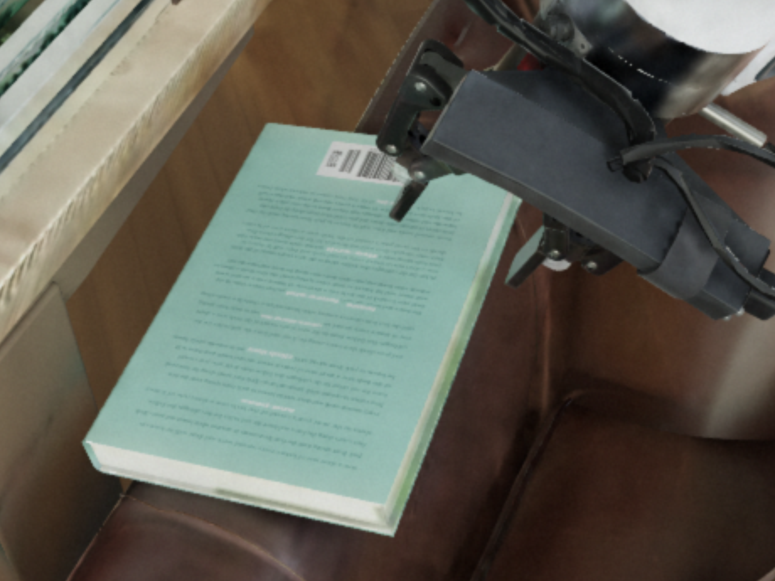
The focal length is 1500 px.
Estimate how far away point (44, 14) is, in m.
0.799
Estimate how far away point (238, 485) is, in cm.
72.2
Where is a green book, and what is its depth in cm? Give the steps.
Pixel: (312, 354)
Opposite edges: (177, 280), (451, 385)
Span in pixels = √((451 - 177)² + (385 - 280)²) = 293 px
Physical span ≈ 15.9 cm
Distance = focal length · physical span / span in pixels = 1500 · 15.9 / 293 = 81.4 cm
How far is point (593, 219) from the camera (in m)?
0.577
